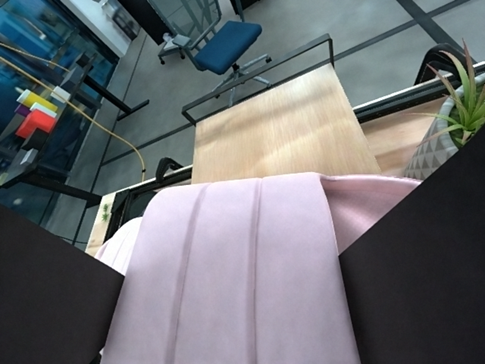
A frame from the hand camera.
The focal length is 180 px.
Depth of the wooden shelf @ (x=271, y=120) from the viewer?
22.1cm.
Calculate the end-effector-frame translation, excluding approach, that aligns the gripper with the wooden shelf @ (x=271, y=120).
4.4cm to the right, 11.7cm up.
